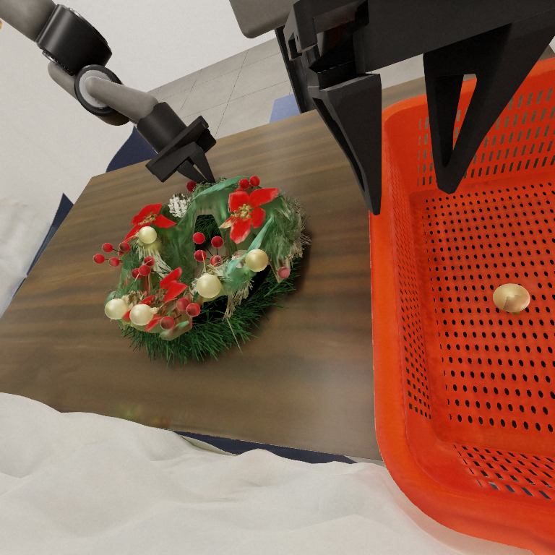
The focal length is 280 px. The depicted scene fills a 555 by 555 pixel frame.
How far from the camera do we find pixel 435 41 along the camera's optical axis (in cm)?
10.5

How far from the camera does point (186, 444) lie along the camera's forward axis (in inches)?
11.89

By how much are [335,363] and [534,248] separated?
21.4cm

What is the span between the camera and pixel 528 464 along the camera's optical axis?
0.175 meters

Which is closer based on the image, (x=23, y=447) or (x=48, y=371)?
(x=23, y=447)

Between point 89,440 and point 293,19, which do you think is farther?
point 89,440

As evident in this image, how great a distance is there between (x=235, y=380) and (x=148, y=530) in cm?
24.7

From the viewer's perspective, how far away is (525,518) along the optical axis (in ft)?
0.404

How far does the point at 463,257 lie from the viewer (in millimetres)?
280

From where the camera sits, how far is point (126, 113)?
0.362 metres

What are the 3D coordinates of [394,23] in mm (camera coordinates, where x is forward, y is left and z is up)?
(101, -42, 91)

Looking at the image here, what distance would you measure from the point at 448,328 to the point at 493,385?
0.053 m

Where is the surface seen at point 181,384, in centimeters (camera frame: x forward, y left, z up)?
(34.0, 11.6, -12.9)

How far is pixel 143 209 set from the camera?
17.29 inches

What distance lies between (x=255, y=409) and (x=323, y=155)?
39.0 centimetres

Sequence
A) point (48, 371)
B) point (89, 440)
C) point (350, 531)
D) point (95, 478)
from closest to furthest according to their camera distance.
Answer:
point (350, 531), point (95, 478), point (89, 440), point (48, 371)

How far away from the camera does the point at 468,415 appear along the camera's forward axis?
22.1 centimetres
